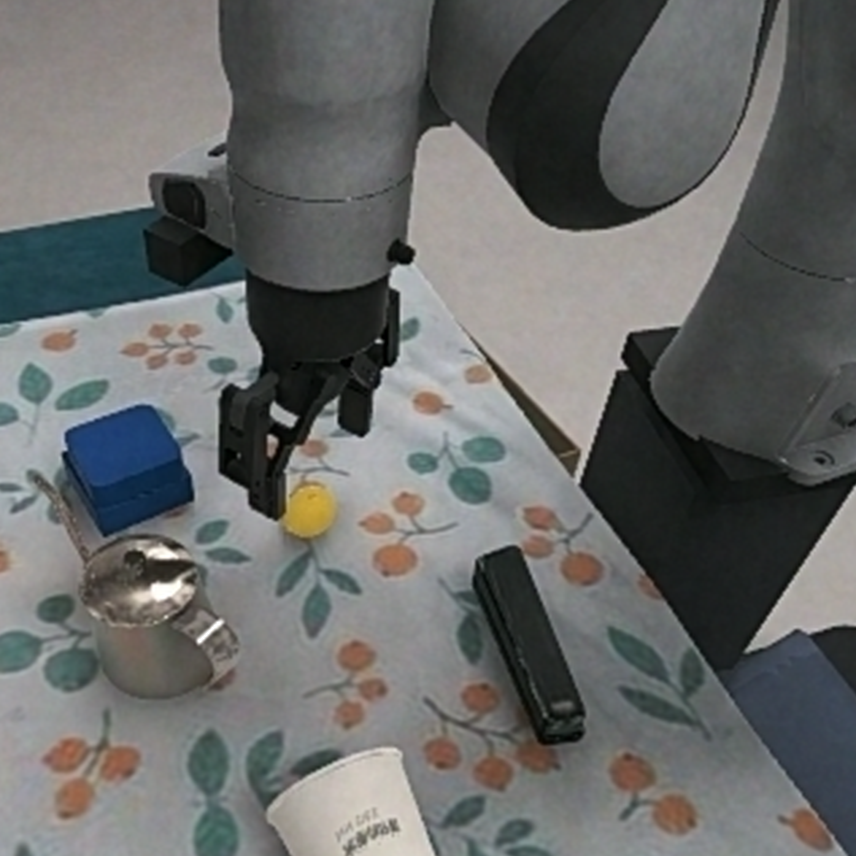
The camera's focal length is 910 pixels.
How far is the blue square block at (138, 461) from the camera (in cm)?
62.5
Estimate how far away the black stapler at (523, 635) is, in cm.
52.8
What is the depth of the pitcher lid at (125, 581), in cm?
50.1
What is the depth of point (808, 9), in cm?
49.9
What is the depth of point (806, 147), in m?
0.522
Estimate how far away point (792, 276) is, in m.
0.565
